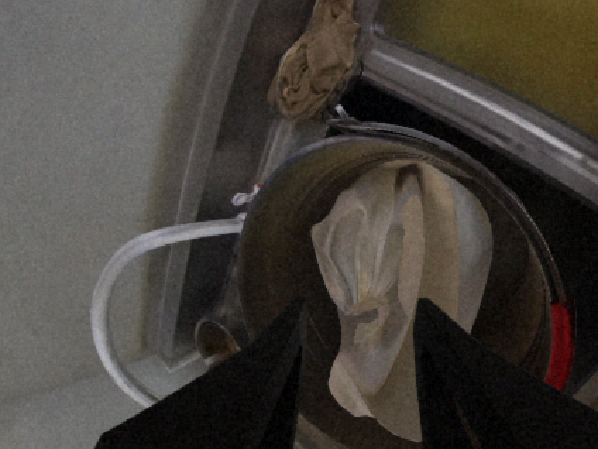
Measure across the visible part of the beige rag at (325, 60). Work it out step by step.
Real span ≈ 16.2 cm
Endpoints: (293, 121), (356, 2)
Apparent span = √((356 − 293)² + (121 − 2)²) = 135 px
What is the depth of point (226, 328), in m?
0.532
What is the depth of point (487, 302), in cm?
47.5
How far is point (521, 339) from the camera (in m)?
0.330
